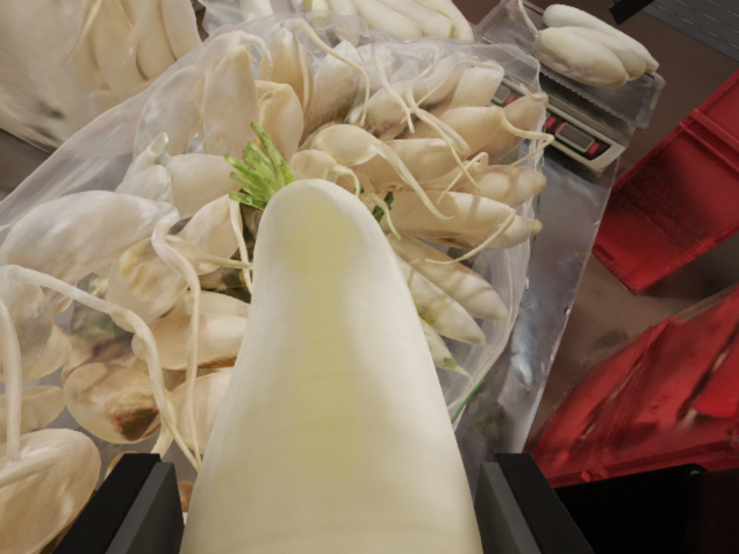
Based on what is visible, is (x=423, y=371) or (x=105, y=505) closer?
(x=105, y=505)

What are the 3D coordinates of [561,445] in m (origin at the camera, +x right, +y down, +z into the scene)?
(0.568, 0.505, 1.287)

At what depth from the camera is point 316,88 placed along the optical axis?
0.479m

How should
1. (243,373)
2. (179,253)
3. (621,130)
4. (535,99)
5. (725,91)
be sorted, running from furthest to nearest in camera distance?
1. (725,91)
2. (621,130)
3. (535,99)
4. (179,253)
5. (243,373)

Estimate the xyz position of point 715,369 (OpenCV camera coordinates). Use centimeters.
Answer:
(76.4, 20.8, 98.8)

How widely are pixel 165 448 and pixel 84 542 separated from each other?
168 millimetres

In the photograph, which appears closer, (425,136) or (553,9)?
(425,136)

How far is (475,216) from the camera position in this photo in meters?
0.464

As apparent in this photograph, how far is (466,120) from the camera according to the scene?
479mm

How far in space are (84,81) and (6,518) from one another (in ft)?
1.273

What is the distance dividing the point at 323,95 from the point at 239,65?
0.200 m

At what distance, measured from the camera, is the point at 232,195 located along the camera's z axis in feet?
0.590

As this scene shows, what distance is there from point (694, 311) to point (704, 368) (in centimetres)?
31.9

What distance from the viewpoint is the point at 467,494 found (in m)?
0.077

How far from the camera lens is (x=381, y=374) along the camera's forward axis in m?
0.079

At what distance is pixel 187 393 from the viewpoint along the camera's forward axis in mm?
197

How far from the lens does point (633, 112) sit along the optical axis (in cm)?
75.1
